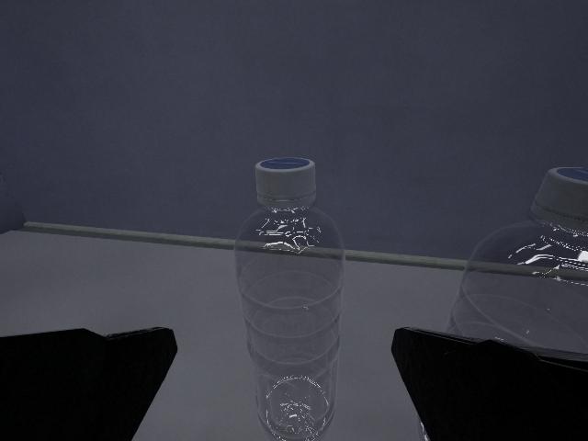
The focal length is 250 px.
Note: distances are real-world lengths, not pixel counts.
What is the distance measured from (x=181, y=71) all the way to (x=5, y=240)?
0.482 metres

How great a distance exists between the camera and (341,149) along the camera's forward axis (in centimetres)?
37.3

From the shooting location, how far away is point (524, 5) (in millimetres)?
272

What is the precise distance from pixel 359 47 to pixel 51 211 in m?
0.671

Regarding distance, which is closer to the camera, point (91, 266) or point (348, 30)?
point (348, 30)

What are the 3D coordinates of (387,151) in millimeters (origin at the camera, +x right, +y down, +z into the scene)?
(133, -99, 361)

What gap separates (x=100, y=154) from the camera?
45.7 cm

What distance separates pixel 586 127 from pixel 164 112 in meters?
0.568

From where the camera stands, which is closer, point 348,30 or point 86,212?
point 348,30

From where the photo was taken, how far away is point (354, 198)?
15.81 inches

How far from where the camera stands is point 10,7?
37.5cm

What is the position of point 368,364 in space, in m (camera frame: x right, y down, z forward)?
(0.074, 0.142, 0.251)

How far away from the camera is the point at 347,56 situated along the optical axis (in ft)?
1.056

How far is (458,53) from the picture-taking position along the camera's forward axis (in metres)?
0.300

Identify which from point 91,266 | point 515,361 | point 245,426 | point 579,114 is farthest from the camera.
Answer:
point 91,266

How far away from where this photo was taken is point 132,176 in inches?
18.28

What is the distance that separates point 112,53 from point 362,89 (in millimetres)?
369

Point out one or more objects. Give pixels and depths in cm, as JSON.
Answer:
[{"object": "clear plastic bottle", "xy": [299, 365], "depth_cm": 14.8}]
